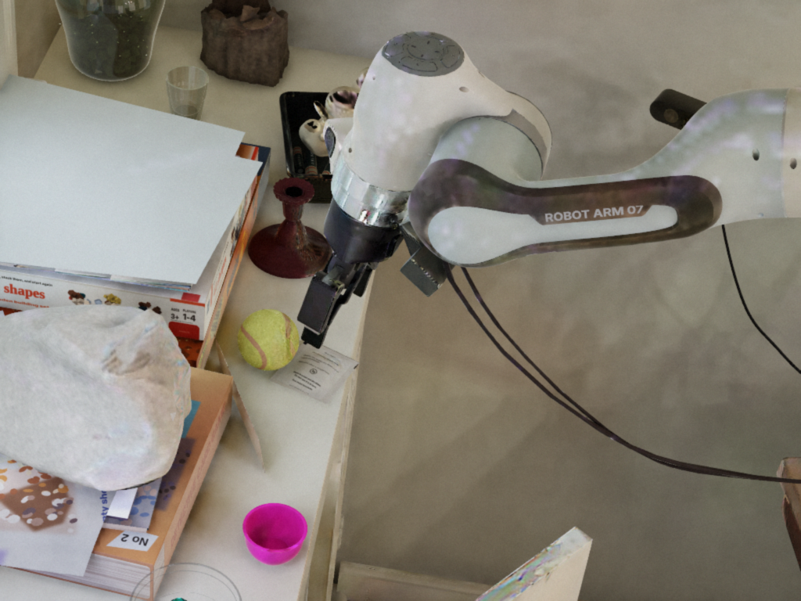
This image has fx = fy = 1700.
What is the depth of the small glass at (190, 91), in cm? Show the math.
Physical span ≈ 4.8 cm
Edges: (166, 86), (206, 95)
Apparent span = √((206 - 166)² + (95 - 86)²) = 41 px
Distance = focal length × physical span / apparent span = 1700 × 4.8 / 41 = 199.0 cm
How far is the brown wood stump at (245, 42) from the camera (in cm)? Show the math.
Physical span ≈ 10.8 cm
Edges: (201, 42), (287, 43)
Apparent span = √((287 - 201)² + (43 - 42)²) = 86 px
Distance = focal length × physical span / apparent span = 1700 × 10.8 / 86 = 213.5 cm
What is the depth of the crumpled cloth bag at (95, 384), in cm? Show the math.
Physical span ≈ 16.3 cm
Edges: (95, 304), (95, 489)
Apparent span = 489 - 304 = 185 px
Distance = focal length × physical span / apparent span = 1700 × 16.3 / 185 = 149.8 cm
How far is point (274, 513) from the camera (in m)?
1.587
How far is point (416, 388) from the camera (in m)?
2.603
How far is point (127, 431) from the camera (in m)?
1.486
